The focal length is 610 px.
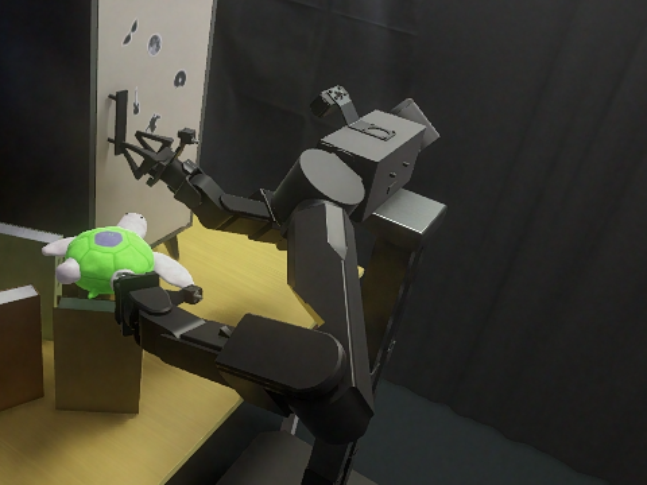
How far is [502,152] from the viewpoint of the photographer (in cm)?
208.4

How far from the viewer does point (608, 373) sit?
2255mm

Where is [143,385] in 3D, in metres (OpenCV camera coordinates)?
(-0.400, 0.319, 1.339)

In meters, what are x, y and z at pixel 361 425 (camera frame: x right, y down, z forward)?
(0.044, 0.211, 0.711)

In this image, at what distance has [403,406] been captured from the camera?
254.6cm

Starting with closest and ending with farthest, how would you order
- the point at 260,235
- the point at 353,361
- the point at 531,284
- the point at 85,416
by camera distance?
the point at 353,361 → the point at 85,416 → the point at 260,235 → the point at 531,284

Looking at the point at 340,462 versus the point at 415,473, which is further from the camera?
the point at 415,473

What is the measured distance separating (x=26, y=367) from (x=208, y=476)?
1.044 meters

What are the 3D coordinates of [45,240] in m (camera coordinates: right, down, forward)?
(-0.593, -0.004, 1.270)

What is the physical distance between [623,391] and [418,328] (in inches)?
29.26

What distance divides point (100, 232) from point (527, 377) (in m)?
1.835

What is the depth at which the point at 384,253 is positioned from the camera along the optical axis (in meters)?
1.136

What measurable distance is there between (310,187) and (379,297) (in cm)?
33.8

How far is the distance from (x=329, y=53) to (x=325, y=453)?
136.3cm

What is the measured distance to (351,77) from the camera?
2.162 m

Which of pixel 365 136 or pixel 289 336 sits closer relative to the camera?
pixel 289 336

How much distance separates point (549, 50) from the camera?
1.913m

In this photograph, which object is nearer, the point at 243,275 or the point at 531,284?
the point at 243,275

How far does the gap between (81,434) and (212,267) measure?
0.687 m

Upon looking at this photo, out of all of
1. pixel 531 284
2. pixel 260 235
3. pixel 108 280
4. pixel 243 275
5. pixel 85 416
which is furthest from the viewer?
pixel 531 284

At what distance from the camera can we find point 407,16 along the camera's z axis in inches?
79.28

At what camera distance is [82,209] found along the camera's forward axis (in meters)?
1.311

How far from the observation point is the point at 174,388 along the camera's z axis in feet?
4.437
